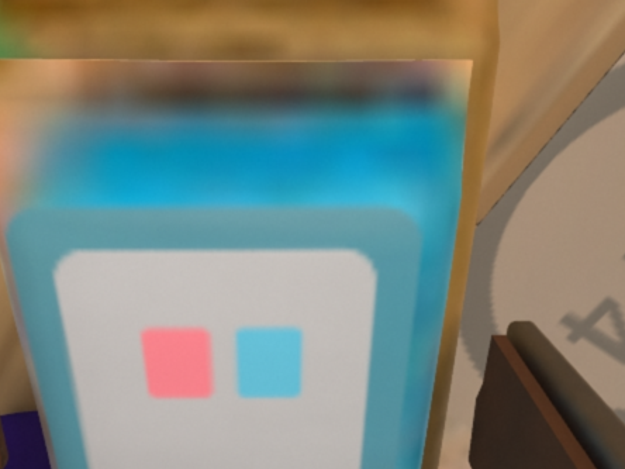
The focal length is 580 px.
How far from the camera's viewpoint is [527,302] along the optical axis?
0.735 feet

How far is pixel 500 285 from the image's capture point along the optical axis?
22.1cm

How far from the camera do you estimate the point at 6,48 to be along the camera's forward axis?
0.245 ft

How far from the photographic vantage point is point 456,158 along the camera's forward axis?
66 millimetres

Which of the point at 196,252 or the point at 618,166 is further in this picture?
the point at 618,166

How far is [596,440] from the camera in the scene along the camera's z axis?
0.06m

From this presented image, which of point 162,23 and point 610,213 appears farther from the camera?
point 610,213

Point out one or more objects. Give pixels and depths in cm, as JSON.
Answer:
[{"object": "small blue packet", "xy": [258, 410], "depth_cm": 7.1}]

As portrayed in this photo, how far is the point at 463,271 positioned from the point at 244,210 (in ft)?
0.15

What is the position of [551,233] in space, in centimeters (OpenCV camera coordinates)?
(8.6, 0.0, 21.4)

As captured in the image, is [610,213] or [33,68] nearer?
[33,68]

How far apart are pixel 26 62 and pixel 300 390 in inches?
1.96

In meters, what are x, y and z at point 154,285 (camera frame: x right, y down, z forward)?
(-0.018, 0.006, 0.064)

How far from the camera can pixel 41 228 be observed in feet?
0.20

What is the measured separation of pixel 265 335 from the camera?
0.07 metres

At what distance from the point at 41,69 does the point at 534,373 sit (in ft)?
0.23

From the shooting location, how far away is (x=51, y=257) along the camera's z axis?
0.202ft

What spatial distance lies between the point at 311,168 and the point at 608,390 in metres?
0.23
